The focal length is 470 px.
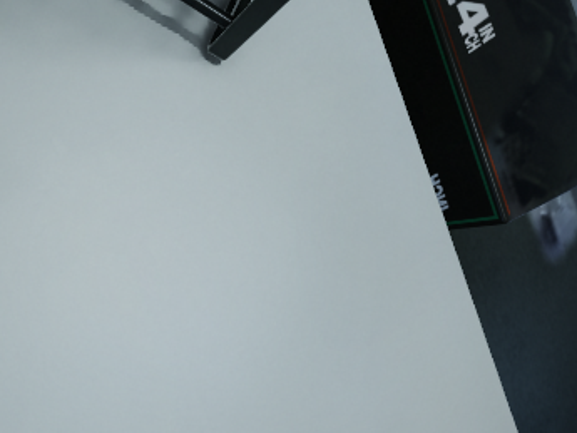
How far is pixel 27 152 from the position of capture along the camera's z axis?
0.877 ft

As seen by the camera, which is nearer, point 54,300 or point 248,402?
point 54,300

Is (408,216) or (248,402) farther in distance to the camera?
(408,216)

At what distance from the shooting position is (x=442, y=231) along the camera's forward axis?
423 mm

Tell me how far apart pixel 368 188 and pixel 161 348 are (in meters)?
0.196

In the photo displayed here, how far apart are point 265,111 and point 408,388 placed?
0.800ft

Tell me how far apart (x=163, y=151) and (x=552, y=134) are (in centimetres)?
117.1

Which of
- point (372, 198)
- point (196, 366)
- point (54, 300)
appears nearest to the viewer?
point (54, 300)

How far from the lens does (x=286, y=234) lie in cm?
34.4

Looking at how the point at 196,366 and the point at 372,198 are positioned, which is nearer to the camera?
the point at 196,366

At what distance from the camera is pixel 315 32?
37.4cm

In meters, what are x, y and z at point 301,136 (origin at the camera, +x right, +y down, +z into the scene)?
(0.012, -0.065, 0.358)

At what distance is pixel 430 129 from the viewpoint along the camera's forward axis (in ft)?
3.698

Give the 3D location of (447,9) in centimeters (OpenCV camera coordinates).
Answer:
(37.6, -48.8, 102.7)

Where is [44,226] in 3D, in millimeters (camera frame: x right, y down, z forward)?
(-133, 3, 269)

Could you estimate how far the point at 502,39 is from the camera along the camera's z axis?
111.7 cm

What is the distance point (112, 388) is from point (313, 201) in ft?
0.577

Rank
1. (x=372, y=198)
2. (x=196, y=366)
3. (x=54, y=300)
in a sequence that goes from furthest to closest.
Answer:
(x=372, y=198) > (x=196, y=366) > (x=54, y=300)

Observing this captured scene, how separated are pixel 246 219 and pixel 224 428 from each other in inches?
5.09

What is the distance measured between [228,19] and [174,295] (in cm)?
17.4

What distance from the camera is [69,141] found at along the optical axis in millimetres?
278

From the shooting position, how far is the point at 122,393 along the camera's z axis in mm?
284

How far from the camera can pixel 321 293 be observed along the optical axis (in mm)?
354
